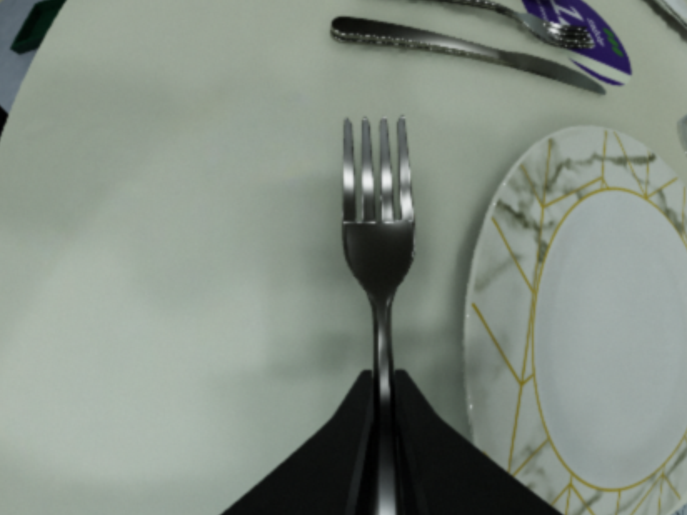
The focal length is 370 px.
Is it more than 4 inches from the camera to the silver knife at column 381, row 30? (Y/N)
Y.
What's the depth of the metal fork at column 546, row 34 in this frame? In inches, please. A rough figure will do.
That's 8 inches.
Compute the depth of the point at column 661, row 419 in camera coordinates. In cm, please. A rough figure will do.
Depth: 16 centimetres.
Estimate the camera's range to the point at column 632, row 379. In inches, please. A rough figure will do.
That's 6 inches.
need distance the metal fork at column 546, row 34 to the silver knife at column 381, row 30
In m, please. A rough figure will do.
Straight line: 0.14 metres.
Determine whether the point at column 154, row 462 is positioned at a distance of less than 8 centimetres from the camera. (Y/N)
N.
